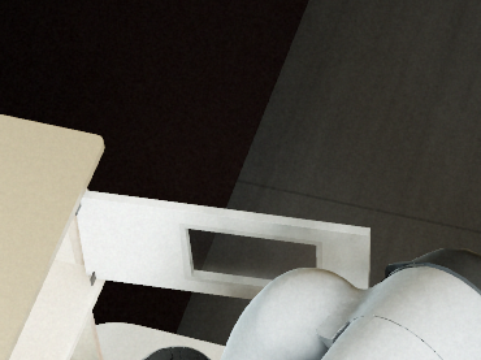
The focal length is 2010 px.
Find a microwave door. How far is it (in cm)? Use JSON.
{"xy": [216, 257], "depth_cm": 183.8}
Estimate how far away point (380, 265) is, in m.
2.90
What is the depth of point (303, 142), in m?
3.04
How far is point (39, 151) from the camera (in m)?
1.82
